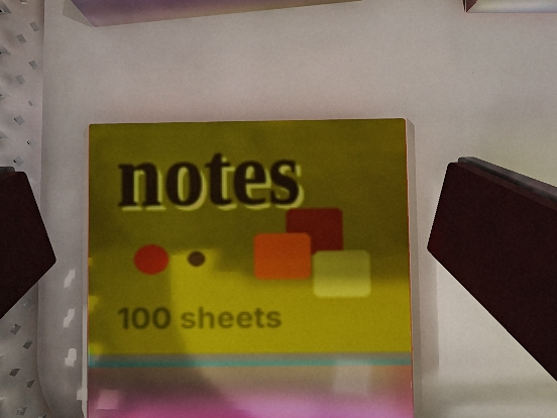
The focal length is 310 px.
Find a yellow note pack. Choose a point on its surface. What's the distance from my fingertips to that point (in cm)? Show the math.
Where the fingertips would meet: pixel (244, 213), depth ≈ 7.4 cm
Yellow note pack: pixel (326, 274), depth ≈ 7.8 cm
Forward = object depth - fingertip depth = 7.8 - 7.4 = 0.4 cm
Right of the fingertips ≈ 2.0 cm
Down from the fingertips ≈ 1.5 cm
Total distance = √(forward² + right² + down²) = √(0.4² + 2.0² + 1.5²) = 2.5 cm
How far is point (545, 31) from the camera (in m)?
0.093
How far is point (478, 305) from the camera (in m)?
0.091
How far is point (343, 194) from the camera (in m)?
0.078
